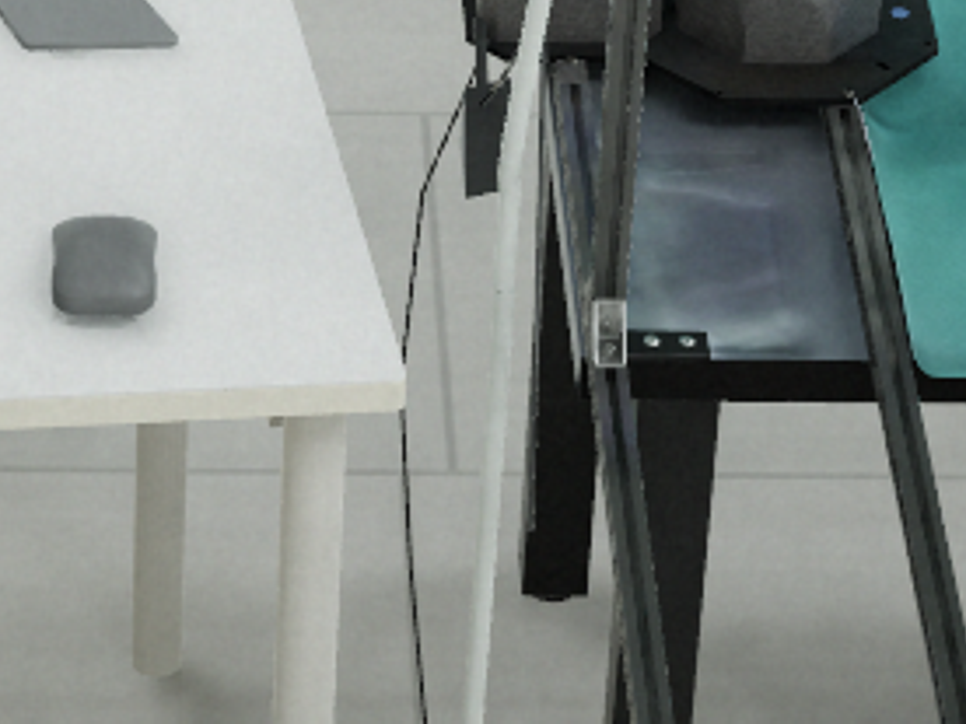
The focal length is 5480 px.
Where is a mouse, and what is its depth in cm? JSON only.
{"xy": [99, 278], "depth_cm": 323.4}
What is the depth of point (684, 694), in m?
3.42
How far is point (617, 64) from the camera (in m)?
3.09
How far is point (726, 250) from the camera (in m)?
3.30
